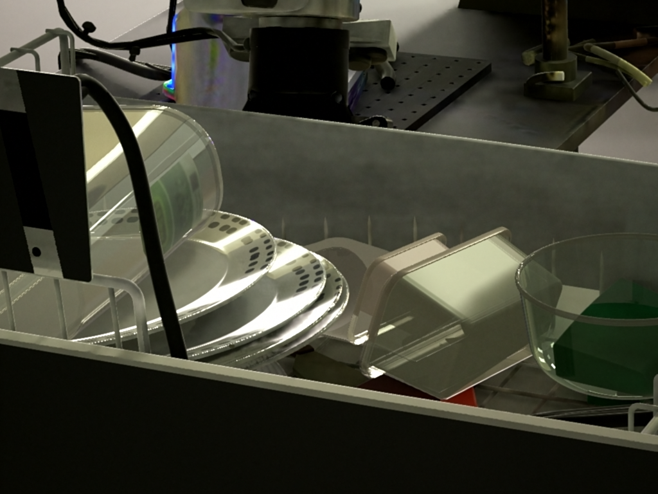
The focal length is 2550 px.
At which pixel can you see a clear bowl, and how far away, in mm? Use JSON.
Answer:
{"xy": [571, 279], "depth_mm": 1701}

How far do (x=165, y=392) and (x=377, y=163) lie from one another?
18.12 inches

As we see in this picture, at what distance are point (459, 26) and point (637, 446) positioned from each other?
163.6 cm

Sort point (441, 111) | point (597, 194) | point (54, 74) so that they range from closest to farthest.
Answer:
point (54, 74) < point (597, 194) < point (441, 111)

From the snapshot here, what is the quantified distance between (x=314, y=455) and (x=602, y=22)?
1.58 meters

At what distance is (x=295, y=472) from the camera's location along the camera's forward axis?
54.01 inches

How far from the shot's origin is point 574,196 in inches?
69.06

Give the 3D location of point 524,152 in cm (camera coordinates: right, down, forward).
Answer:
(13.5, -6.5, 175.9)

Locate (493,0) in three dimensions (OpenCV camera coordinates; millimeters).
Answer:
(189, -283, 2931)

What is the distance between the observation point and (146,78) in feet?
8.99

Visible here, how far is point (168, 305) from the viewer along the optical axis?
1430 mm

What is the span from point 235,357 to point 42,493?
0.555 feet

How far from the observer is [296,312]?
5.227ft

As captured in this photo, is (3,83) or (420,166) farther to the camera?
(420,166)

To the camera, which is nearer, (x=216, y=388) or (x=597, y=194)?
(x=216, y=388)

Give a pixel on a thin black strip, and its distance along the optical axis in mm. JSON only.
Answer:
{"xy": [160, 271], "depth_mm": 1433}

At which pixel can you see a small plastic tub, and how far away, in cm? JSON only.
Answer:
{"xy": [441, 348], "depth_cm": 162.8}

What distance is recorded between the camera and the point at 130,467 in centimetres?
142.0

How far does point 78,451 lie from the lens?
1.43 meters

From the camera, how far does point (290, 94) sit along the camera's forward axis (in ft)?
6.21
